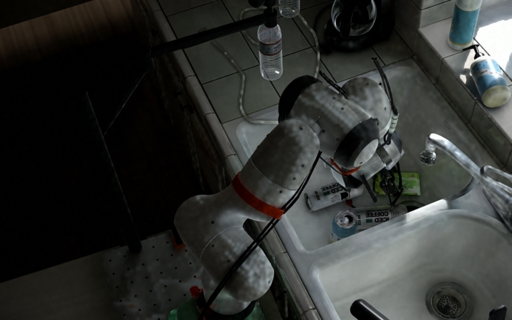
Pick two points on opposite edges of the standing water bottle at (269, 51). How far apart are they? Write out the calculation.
Actual size ≈ 6.0 cm
Edge pixels: (259, 52), (281, 51)
Size in pixels = √((281 − 259)² + (52 − 51)²) = 22 px
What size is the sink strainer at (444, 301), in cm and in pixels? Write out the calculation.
Actual size ≈ 8.2 cm
Edge pixels: (433, 295), (464, 311)
Size in pixels = √((464 − 433)² + (311 − 295)²) = 35 px
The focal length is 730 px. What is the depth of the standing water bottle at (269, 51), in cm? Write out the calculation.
Distance = focal length × actual size / size in pixels = 730 × 6.0 / 22 = 199.1 cm
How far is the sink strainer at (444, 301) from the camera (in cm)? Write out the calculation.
Distance = focal length × actual size / size in pixels = 730 × 8.2 / 35 = 171.0 cm
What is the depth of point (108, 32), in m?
3.493
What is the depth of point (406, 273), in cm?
180.4
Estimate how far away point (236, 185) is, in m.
1.381
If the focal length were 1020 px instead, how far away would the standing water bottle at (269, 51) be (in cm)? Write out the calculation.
Distance = focal length × actual size / size in pixels = 1020 × 6.0 / 22 = 278.2 cm
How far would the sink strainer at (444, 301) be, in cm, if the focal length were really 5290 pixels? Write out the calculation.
Distance = focal length × actual size / size in pixels = 5290 × 8.2 / 35 = 1239.4 cm
